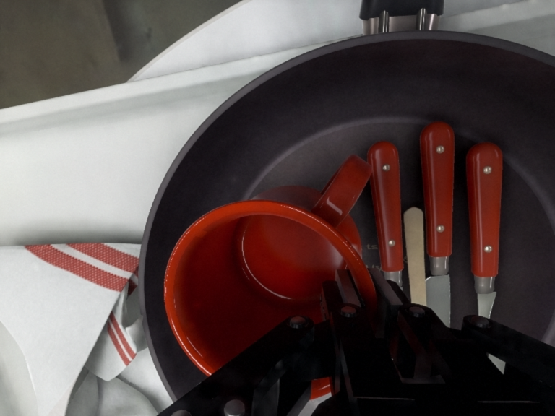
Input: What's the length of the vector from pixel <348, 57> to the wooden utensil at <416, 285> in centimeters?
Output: Roughly 15.4 centimeters.
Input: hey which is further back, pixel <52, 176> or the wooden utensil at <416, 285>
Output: I think pixel <52, 176>.
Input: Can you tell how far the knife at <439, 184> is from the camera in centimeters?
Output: Estimated at 22.4 centimeters.
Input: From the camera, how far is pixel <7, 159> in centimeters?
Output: The camera is 29.3 centimeters from pixel <7, 159>.
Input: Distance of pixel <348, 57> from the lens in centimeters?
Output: About 18.9 centimeters from the camera.
